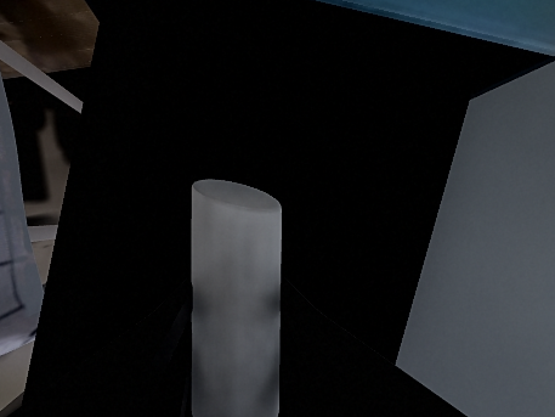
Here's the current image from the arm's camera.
Compared with the spot at column 374, row 75, is the spot at column 115, row 62 farther from the camera? Write 1 for yes and 0 for no.

0

closer one? the spot at column 183, row 71 / the spot at column 498, row 23
Tell me briefly.

The spot at column 498, row 23 is the nearer one.

How far away from the viewer does the small white cylinder located at column 224, row 395 sit? Tell me briefly.

About 8.4 cm from the camera.

Compute the depth of the spot at column 112, row 101 in camera coordinates. Tell me briefly.

9.9 cm from the camera.

What's the camera's distance to the spot at column 219, row 298? Tell me briefly.

Roughly 8.5 cm.

